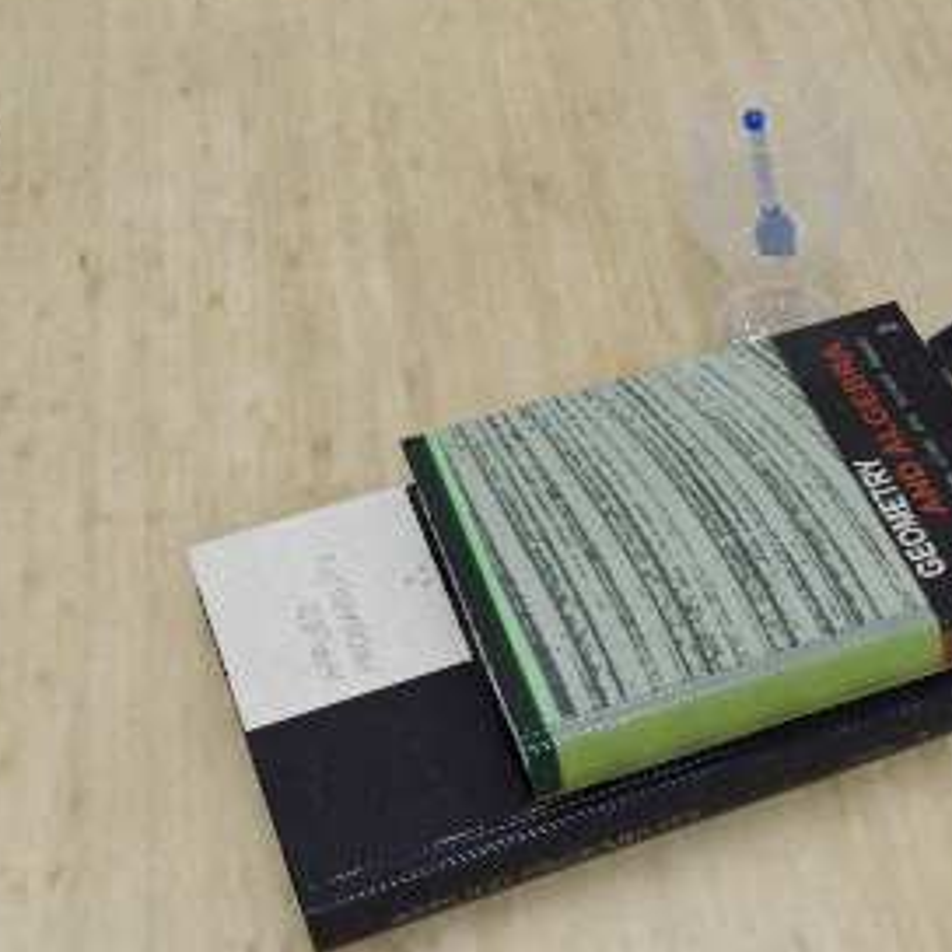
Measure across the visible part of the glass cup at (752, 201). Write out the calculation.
Physical size ≈ 8.3 cm
Opposite edges: (686, 201), (860, 201)
Size in the image = 860 - 686 = 174 px
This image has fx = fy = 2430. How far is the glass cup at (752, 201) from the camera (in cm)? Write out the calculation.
Depth = focal length * physical size / size in the image = 2430 * 8.3 / 174 = 115.9 cm
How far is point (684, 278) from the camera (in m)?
1.260
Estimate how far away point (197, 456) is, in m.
1.162
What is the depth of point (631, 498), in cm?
105.0
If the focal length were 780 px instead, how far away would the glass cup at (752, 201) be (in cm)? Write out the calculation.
Depth = focal length * physical size / size in the image = 780 * 8.3 / 174 = 37.2 cm
